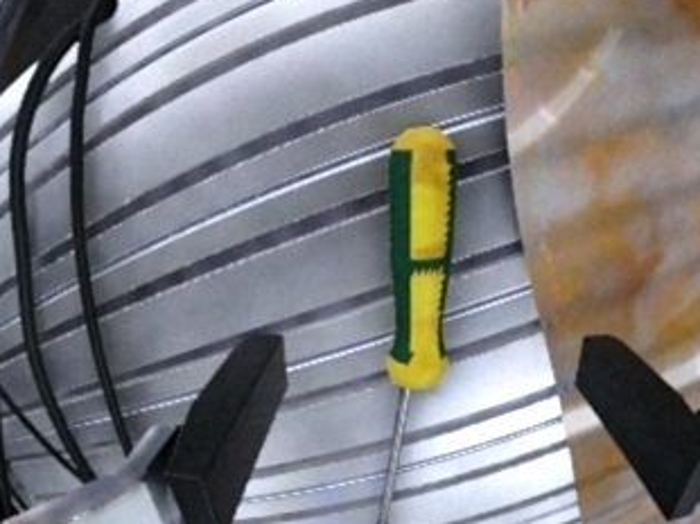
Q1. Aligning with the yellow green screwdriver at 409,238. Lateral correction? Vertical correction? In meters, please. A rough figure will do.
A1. 0.01 to the left and 0.02 up

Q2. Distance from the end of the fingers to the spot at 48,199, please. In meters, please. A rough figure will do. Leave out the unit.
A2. 0.21

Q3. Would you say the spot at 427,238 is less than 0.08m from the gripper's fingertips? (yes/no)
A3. yes

